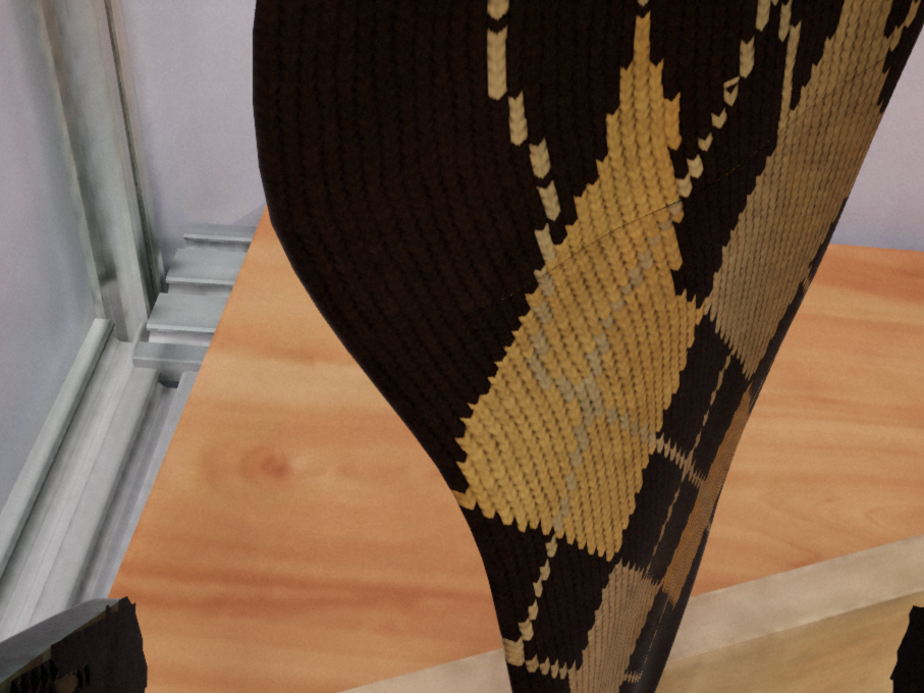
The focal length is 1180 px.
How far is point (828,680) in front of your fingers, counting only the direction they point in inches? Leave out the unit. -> 4.1
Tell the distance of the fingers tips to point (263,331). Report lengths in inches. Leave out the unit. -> 13.1
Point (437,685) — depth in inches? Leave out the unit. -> 9.9
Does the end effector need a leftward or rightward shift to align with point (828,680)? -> right
